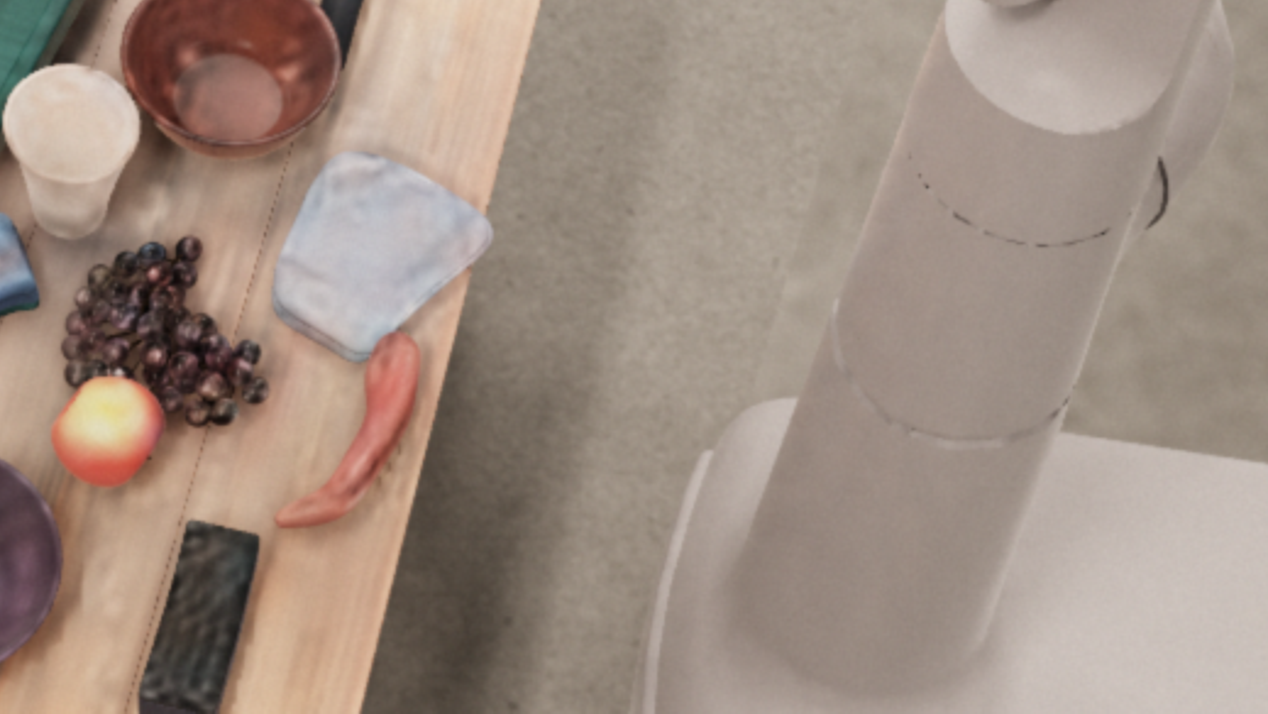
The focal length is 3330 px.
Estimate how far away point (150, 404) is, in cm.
214.7
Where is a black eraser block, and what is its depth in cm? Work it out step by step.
Position in the image: (223, 583)
Endpoints: (164, 613), (239, 635)
Span in the image = √((239 - 164)² + (635 - 613)²) = 78 px
True span ≈ 4.9 cm
Distance from the camera = focal length · true span / span in the image = 3330 · 4.9 / 78 = 209.2 cm
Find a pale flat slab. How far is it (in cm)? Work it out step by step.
Position in the image: (399, 243)
Endpoints: (296, 215), (432, 296)
Span in the image = √((432 - 296)² + (296 - 215)²) = 158 px
True span ≈ 11.0 cm
Distance from the camera = focal length · true span / span in the image = 3330 · 11.0 / 158 = 231.8 cm
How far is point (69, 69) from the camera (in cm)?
221.8
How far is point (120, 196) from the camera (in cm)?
229.7
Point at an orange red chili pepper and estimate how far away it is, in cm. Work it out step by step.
Position in the image: (387, 372)
Endpoints: (310, 525), (417, 342)
Span in the image = √((417 - 310)² + (525 - 342)²) = 212 px
True span ≈ 14.7 cm
Distance from the camera = focal length · true span / span in the image = 3330 · 14.7 / 212 = 230.9 cm
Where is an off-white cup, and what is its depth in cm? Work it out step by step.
Position in the image: (62, 143)
Endpoints: (2, 119), (119, 172)
Span in the image = √((119 - 2)² + (172 - 119)²) = 128 px
True span ≈ 8.6 cm
Distance from the camera = focal length · true span / span in the image = 3330 · 8.6 / 128 = 223.7 cm
